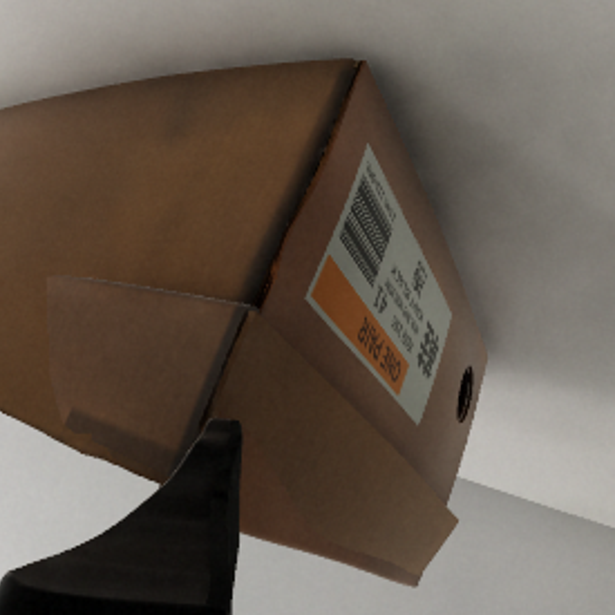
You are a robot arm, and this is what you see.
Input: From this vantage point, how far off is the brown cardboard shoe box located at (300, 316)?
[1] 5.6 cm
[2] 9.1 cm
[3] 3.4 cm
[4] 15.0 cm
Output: 4
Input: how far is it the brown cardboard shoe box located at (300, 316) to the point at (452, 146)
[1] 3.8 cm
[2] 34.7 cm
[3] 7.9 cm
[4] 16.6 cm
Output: 3
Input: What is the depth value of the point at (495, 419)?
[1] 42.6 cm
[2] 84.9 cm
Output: 1
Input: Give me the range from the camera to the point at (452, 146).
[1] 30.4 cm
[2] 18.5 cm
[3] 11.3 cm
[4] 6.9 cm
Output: 2
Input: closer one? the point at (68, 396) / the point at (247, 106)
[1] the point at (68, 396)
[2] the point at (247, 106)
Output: 1
